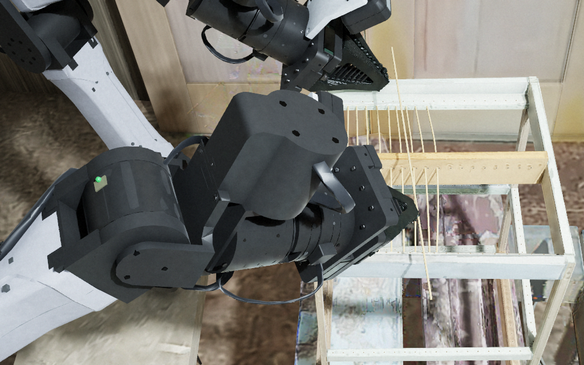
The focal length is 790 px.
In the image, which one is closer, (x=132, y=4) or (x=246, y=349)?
(x=246, y=349)

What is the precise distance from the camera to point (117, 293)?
19.10 inches

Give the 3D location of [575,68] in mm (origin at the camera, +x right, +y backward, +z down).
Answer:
(636, -1773, -257)

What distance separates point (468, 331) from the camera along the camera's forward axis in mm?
993

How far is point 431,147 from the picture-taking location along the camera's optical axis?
1.96m

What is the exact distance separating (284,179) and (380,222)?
0.348 ft

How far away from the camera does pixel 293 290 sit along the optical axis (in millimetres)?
1691

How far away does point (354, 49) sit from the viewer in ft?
2.42

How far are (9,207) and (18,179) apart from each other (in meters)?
0.10

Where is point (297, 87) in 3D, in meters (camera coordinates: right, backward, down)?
(0.006, -0.733, -0.088)

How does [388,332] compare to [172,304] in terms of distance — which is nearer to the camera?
[388,332]

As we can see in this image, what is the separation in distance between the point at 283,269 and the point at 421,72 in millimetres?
562

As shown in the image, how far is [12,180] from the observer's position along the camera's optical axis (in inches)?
81.09

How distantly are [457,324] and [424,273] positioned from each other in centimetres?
36.9

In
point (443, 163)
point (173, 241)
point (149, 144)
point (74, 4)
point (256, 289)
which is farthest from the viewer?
point (256, 289)

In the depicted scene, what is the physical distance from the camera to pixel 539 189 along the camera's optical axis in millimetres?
1840

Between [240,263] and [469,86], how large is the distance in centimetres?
37.7

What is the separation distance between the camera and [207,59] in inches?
74.63

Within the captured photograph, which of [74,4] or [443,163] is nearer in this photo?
[443,163]

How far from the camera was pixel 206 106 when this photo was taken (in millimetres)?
2015

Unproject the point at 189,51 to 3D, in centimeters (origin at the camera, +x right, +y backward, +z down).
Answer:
(-24.6, -188.6, -31.3)

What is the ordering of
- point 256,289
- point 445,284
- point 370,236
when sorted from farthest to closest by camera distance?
point 256,289, point 445,284, point 370,236

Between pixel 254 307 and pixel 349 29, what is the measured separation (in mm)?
1056
